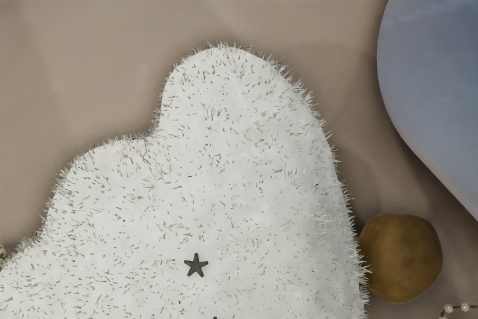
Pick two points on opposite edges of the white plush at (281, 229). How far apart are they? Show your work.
True span ≈ 8.3 cm
Endpoints: (37, 229), (435, 229)
Span in the image = 435 - 37 = 398 px
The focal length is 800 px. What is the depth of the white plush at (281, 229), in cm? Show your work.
Depth = focal length × true span / span in the image = 800 × 8.3 / 398 = 16.7 cm
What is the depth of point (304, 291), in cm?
15.4
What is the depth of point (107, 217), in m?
0.156
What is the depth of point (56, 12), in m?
0.183
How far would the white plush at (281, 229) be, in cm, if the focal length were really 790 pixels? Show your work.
Depth = focal length × true span / span in the image = 790 × 8.3 / 398 = 16.5 cm
